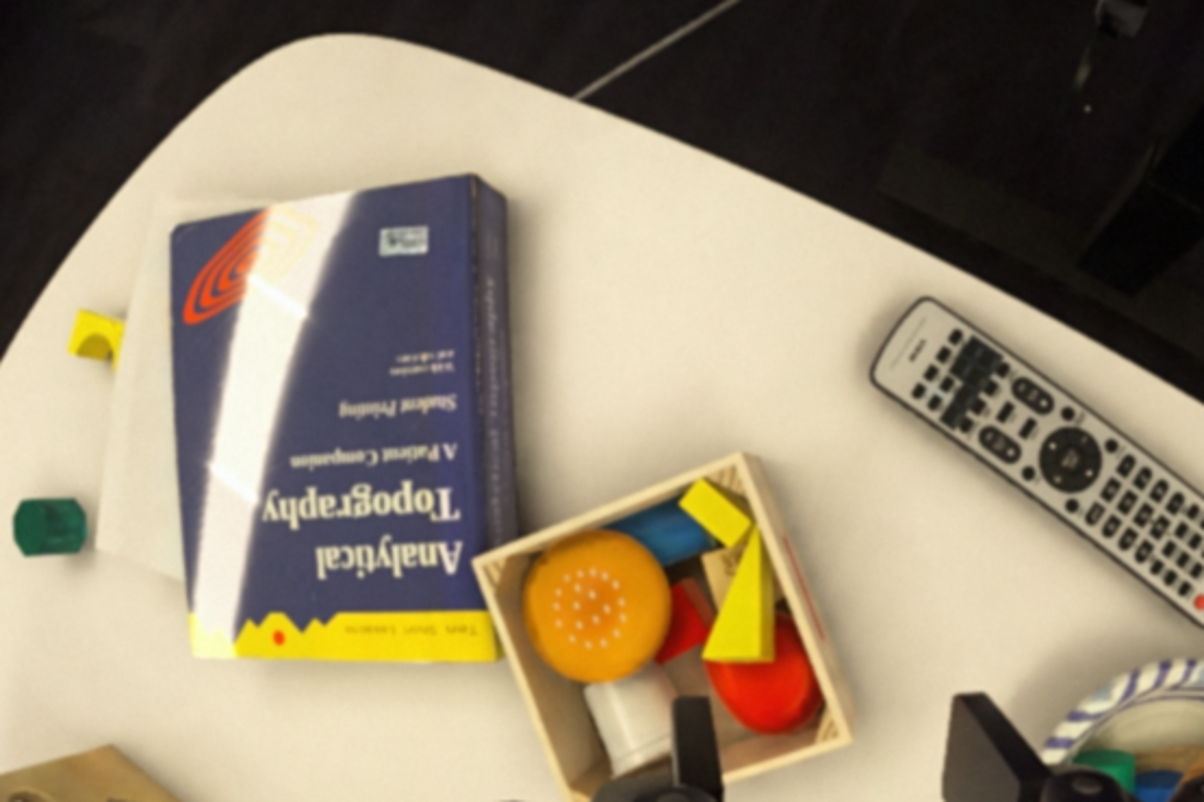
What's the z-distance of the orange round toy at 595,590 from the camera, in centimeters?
41.7 centimeters
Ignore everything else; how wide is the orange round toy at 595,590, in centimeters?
6.9 centimeters
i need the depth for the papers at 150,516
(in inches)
19.3 inches
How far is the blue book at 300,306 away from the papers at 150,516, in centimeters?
15.2 centimeters
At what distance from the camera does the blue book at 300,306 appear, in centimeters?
46.3 centimeters
